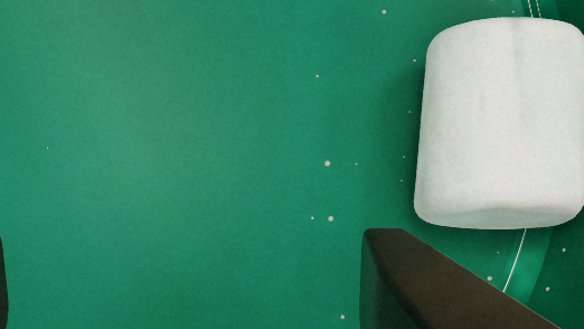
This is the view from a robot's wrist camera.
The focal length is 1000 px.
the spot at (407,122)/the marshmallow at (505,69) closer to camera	marshmallow at (505,69)
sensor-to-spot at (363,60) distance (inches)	7
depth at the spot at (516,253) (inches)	7
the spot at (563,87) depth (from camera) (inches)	6
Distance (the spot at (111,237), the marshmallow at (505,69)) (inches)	3
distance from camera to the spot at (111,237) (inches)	7
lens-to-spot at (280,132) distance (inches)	7
